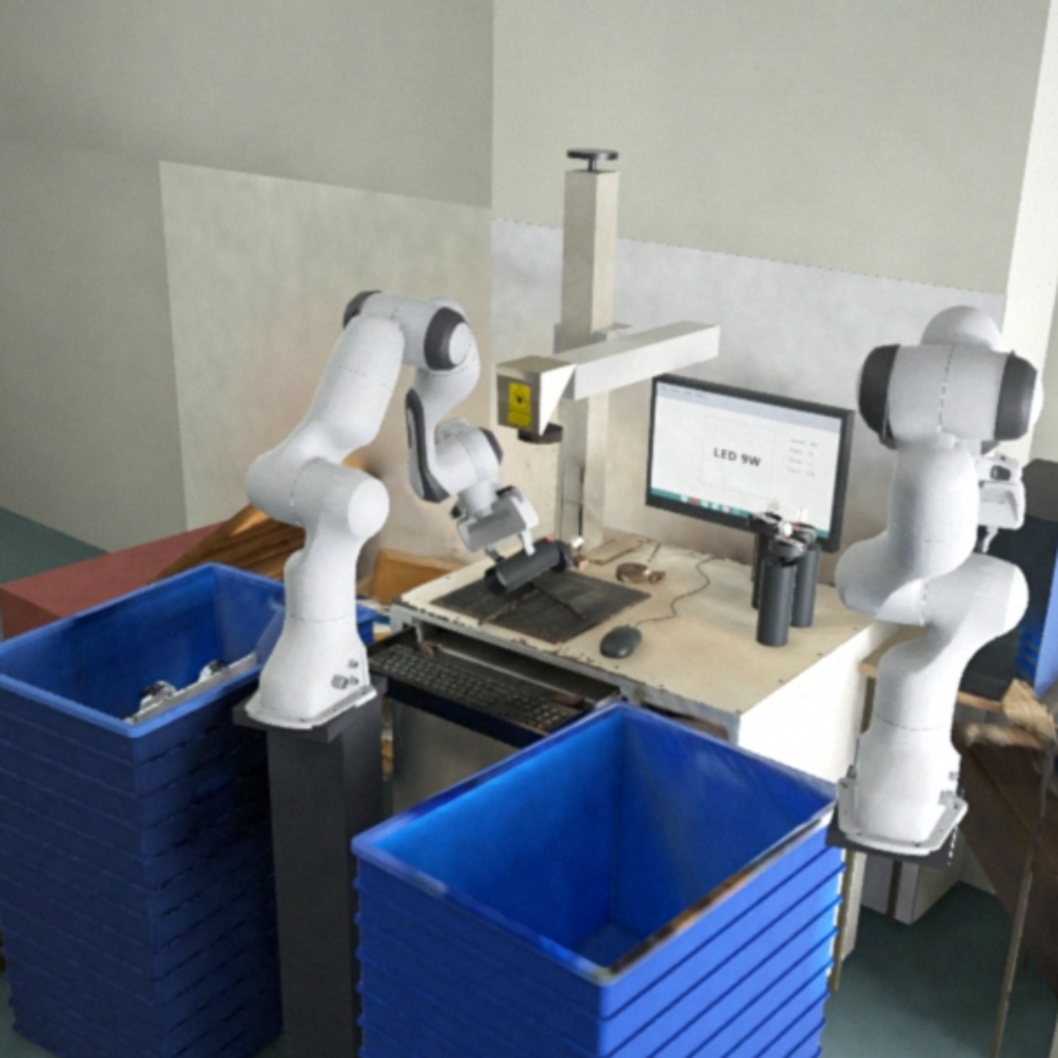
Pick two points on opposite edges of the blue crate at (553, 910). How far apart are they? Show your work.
Real span ≈ 74.8 cm
Edges: (361, 995), (829, 995)
Span in the image = 829 − 361 = 468 px
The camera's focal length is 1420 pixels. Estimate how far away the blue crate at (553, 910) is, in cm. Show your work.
Distance = focal length × real span / span in the image = 1420 × 74.8 / 468 = 227.0 cm
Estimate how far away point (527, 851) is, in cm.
230.1
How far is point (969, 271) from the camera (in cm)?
271.4
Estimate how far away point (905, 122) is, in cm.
271.2
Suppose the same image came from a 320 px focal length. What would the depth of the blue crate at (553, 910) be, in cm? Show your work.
Distance = focal length × real span / span in the image = 320 × 74.8 / 468 = 51.1 cm
